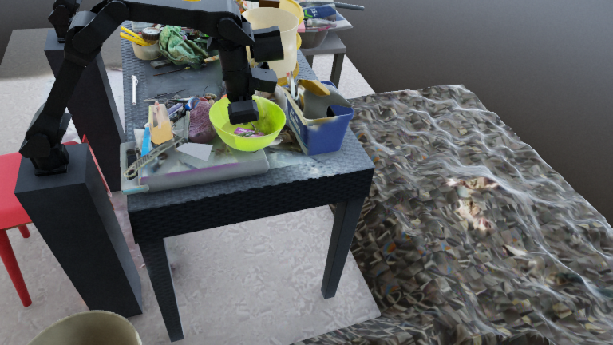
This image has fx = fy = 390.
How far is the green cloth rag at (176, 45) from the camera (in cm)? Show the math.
Actual size ≈ 16.5 cm
Opposite edges: (161, 31), (200, 68)
Size in the image = sqrt((200 - 161)^2 + (68 - 31)^2) = 54 px
Distance = focal length * actual size / size in the image = 390 * 16.5 / 54 = 119.2 cm
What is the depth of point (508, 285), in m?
1.397
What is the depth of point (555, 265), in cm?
146.3
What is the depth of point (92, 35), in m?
0.678
